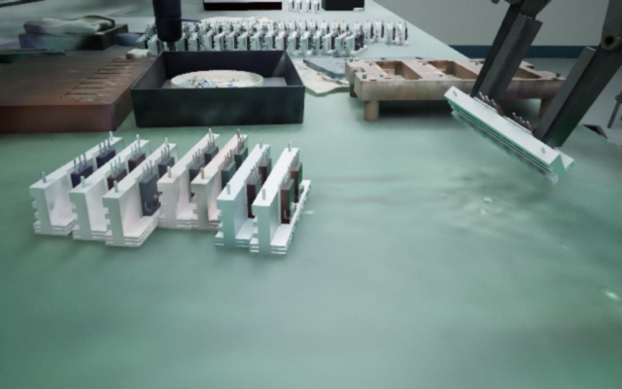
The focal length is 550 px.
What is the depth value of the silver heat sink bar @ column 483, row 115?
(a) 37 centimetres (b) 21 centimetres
(a) 37 centimetres
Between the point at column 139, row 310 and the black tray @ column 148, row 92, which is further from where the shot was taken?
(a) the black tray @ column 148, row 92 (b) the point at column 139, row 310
(a) the black tray @ column 148, row 92
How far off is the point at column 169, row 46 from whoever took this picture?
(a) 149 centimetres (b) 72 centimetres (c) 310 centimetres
(b) 72 centimetres
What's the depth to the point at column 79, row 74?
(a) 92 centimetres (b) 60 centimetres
(b) 60 centimetres
